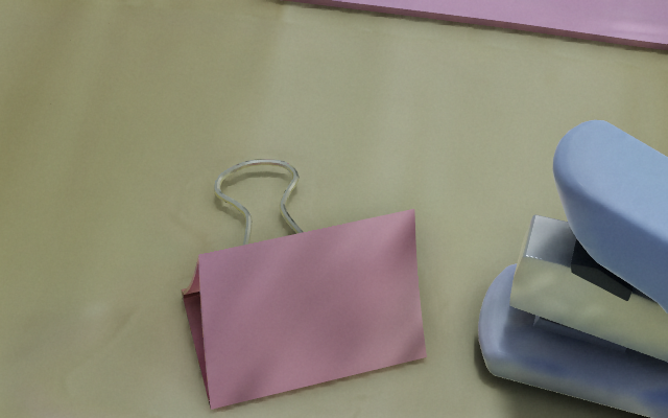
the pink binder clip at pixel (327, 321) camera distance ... 32.2 cm
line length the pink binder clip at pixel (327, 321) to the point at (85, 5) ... 12.7 cm
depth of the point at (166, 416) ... 31.2 cm
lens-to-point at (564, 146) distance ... 28.8 cm
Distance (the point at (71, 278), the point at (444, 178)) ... 9.5 cm
